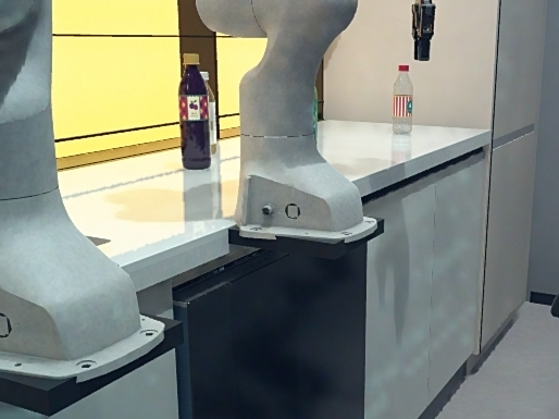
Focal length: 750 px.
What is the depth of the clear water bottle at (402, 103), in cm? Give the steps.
Physical size ≈ 19.5 cm
Edge pixels: (402, 65), (402, 133)
Size in pixels = 133 - 65 = 68 px
Depth = focal length * physical size / size in pixels = 750 * 19.5 / 68 = 215.1 cm
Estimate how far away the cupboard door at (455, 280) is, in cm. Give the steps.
Physical size ≈ 66.5 cm
Edge pixels: (452, 375), (459, 161)
Size in pixels = sqrt((459 - 452)^2 + (375 - 161)^2) = 214 px
Depth = focal length * physical size / size in pixels = 750 * 66.5 / 214 = 233.1 cm
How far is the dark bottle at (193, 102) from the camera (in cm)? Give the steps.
Physical size ≈ 21.5 cm
Edge pixels: (191, 64), (197, 170)
Size in pixels = sqrt((197 - 191)^2 + (170 - 64)^2) = 106 px
Depth = focal length * physical size / size in pixels = 750 * 21.5 / 106 = 152.1 cm
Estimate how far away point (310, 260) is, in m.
1.34
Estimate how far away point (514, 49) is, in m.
2.45
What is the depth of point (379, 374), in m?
1.76
